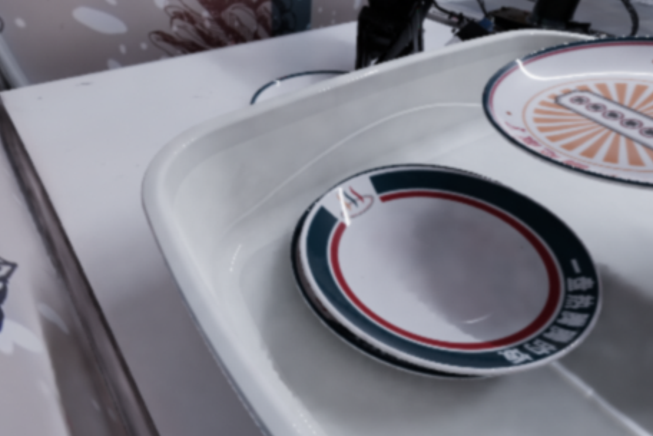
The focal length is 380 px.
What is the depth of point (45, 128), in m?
0.392
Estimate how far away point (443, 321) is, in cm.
21.2
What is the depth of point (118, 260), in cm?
26.9
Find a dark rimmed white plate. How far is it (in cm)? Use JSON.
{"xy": [521, 284], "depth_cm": 23.2}
